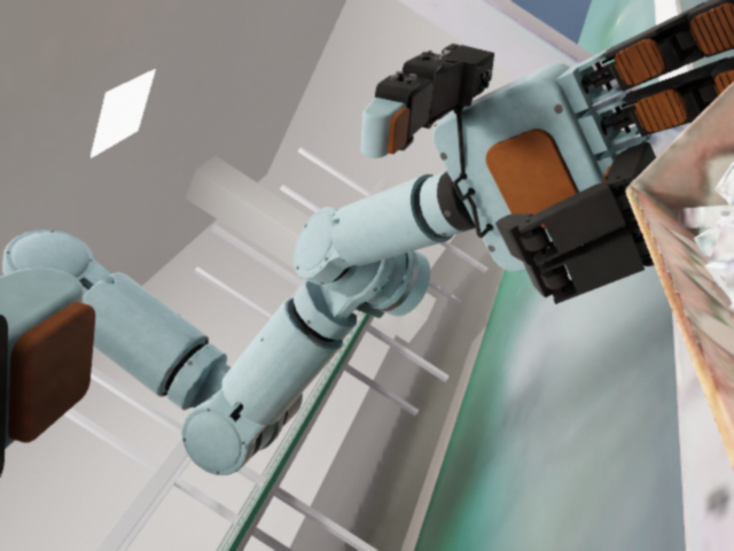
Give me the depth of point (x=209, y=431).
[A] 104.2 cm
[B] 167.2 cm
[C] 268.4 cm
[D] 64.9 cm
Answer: [D]
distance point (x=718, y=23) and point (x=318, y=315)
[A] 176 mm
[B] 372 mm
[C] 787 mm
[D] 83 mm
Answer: [B]
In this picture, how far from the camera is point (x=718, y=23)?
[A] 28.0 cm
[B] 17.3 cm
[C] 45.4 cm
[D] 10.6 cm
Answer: [A]
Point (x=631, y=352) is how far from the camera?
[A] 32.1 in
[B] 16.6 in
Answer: [B]
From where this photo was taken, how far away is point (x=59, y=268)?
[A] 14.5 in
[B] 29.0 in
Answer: [B]
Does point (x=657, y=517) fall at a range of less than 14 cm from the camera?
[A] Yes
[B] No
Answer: [B]
